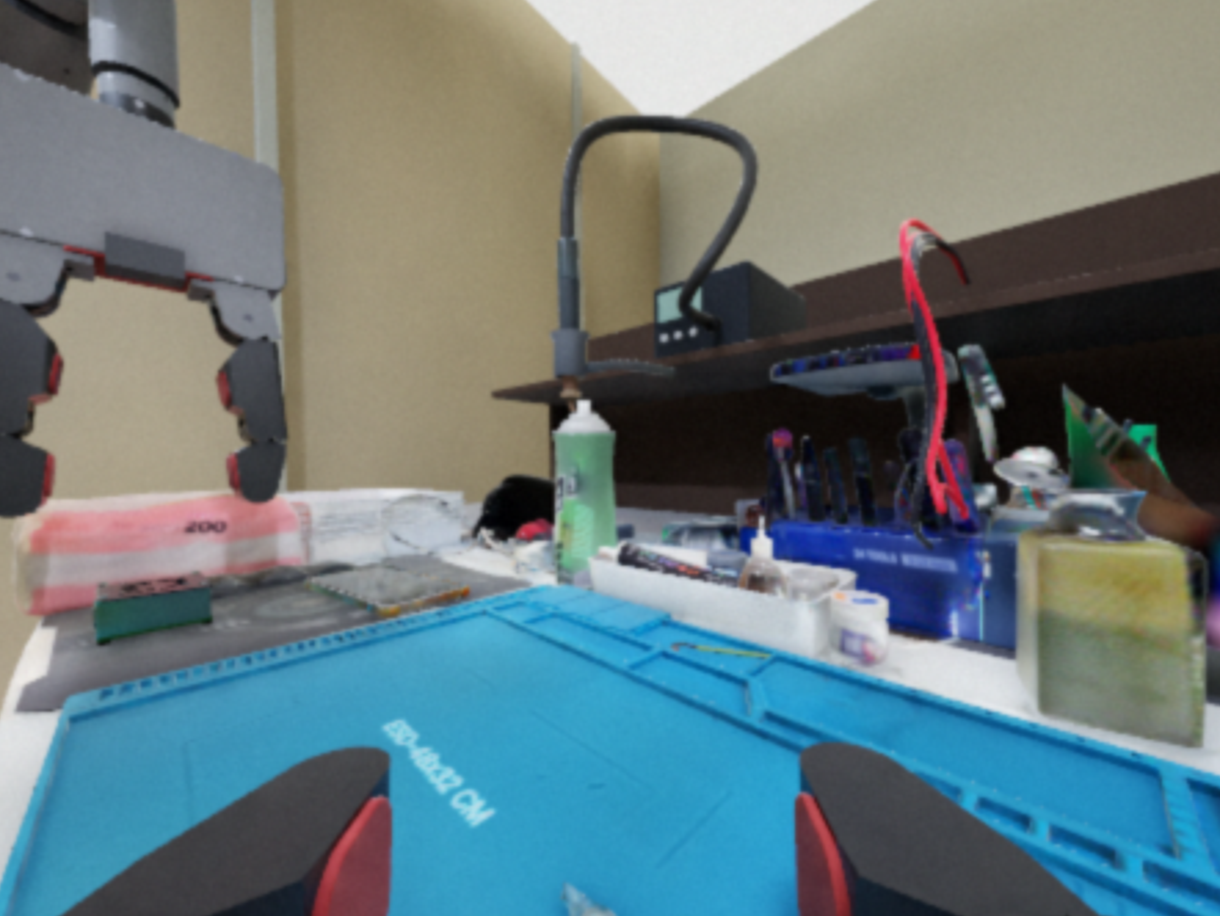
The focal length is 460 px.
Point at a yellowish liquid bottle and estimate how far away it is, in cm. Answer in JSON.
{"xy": [1124, 641], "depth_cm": 21.1}
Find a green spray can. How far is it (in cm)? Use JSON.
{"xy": [592, 528], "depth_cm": 46.6}
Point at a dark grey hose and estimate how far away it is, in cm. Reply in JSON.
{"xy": [581, 139], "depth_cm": 60.8}
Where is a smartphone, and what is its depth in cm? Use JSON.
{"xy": [398, 589], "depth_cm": 42.6}
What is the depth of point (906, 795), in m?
0.102
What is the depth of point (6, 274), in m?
0.303
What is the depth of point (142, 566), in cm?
43.7
